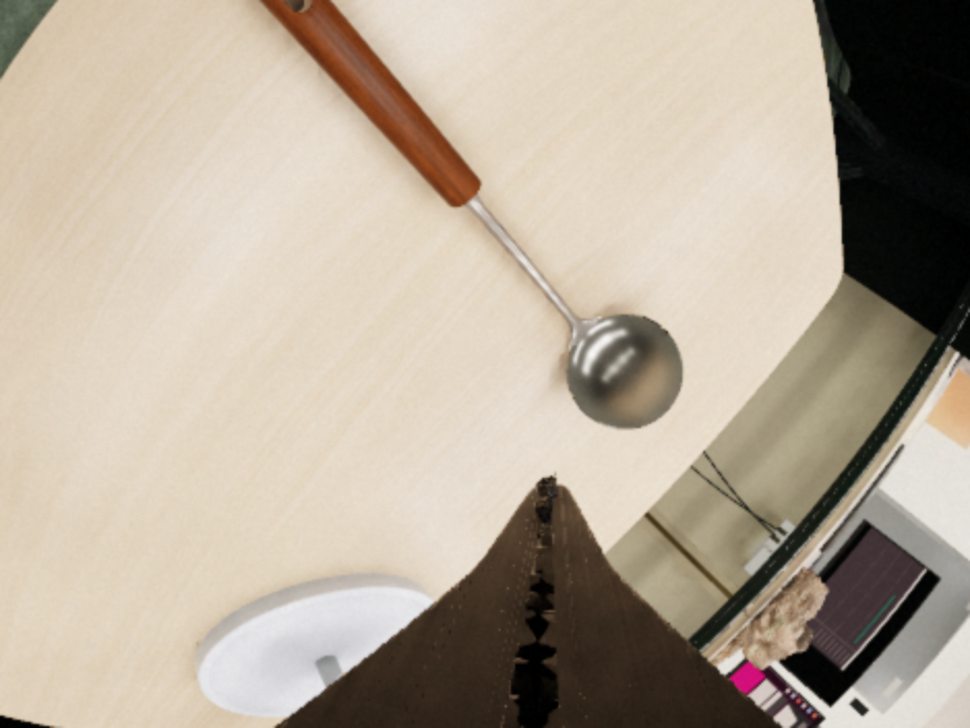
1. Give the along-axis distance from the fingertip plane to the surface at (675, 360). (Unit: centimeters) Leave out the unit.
20.4
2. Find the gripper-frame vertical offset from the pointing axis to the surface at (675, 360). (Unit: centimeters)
7.4 down
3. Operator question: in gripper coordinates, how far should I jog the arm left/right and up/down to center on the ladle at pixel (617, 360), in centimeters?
3.6 to the right; 8.3 down
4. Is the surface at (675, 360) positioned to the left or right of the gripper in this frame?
right
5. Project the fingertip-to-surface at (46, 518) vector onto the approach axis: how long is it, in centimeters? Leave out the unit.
3.0
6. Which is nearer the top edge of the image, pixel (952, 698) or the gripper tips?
the gripper tips
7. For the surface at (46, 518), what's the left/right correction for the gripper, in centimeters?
24.6 to the left
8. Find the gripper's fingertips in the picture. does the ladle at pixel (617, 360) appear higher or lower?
higher
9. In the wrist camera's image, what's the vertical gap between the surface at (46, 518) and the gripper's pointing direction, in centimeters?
7.6 down
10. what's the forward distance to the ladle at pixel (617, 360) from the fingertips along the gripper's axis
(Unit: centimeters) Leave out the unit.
22.1
